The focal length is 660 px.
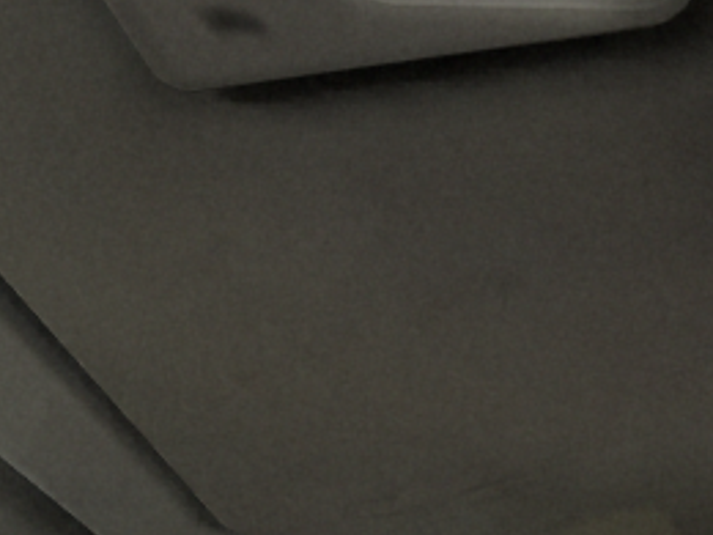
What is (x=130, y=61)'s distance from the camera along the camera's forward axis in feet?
0.28

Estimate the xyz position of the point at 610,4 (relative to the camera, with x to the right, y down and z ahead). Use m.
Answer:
(0.028, -0.028, 0.065)

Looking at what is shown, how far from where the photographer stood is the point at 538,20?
2.66 inches

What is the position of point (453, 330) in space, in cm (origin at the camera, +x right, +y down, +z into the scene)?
(1.8, 1.0, 12.3)

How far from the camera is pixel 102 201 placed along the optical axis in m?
0.11

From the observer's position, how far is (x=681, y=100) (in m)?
0.08

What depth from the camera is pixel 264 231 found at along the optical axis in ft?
0.35

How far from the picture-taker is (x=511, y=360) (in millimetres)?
129

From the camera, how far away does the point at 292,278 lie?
0.383 ft

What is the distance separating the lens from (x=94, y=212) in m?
0.11

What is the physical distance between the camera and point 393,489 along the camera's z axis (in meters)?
0.18

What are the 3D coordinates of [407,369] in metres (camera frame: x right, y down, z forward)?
(0.011, 0.018, 0.135)
